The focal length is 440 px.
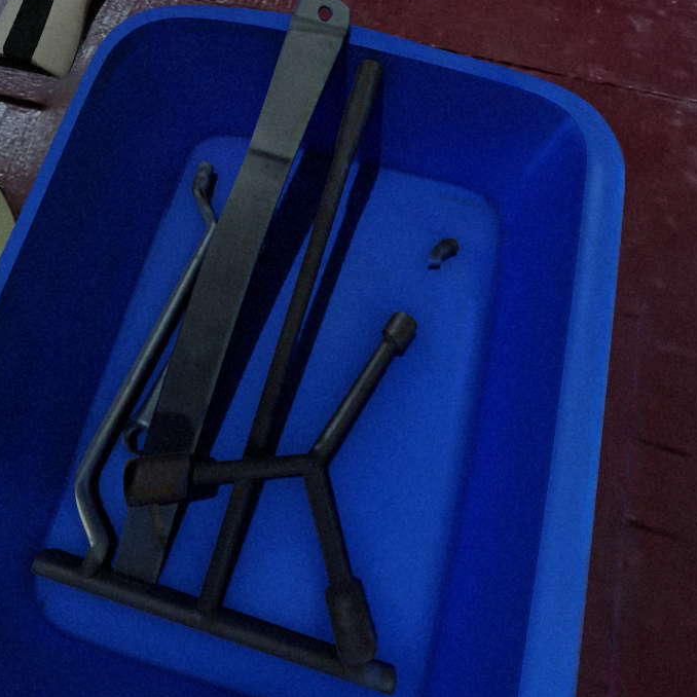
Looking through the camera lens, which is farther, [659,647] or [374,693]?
[659,647]

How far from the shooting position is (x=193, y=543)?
0.240 m

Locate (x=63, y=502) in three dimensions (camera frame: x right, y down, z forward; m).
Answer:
(-0.159, 0.083, 0.234)

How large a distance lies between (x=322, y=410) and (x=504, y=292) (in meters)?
0.125

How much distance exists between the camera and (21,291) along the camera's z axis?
17.5 cm

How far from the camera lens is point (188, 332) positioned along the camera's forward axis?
214 mm

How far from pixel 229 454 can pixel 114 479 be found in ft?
0.214

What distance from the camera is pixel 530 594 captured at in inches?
7.08

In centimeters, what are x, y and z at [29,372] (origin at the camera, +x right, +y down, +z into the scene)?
(-15.2, 1.1, 19.2)

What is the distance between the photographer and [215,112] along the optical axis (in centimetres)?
25.1

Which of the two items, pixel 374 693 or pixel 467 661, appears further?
pixel 374 693

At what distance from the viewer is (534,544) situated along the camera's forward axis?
18.5cm

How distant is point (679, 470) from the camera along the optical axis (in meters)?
0.282

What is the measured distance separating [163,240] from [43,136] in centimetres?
12.0

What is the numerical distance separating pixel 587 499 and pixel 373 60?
0.706 ft

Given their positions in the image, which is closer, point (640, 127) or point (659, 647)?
point (659, 647)

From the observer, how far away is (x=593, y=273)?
0.199m

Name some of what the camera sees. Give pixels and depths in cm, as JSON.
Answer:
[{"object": "bent metal rod", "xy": [94, 555], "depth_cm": 22.1}, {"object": "flat metal bar", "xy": [213, 320], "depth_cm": 21.4}]
